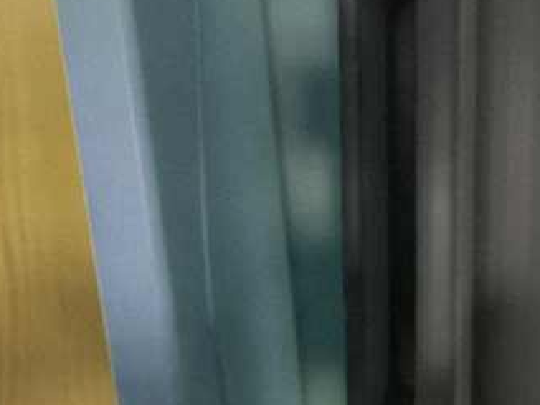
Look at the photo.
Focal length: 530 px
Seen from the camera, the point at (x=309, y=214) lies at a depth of 263 millimeters.
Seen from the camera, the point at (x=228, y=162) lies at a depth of 150 millimeters.
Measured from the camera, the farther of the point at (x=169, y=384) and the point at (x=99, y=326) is the point at (x=99, y=326).
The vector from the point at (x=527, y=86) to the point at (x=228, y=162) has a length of 84 millimeters.
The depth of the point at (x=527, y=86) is 132 millimeters.
